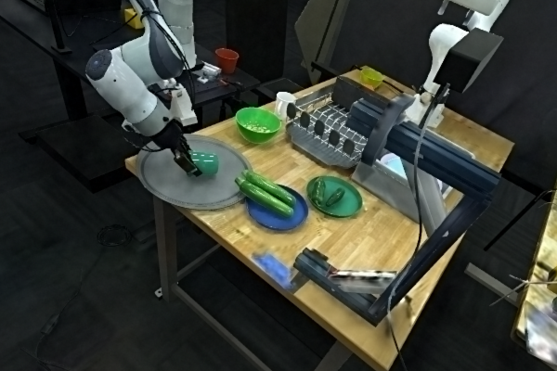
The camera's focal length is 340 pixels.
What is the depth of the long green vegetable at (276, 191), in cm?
97.1
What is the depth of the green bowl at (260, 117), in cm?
120.9
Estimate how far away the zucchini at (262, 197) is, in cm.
96.4
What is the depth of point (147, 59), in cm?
74.6
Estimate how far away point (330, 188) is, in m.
1.109
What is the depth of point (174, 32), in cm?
116.8
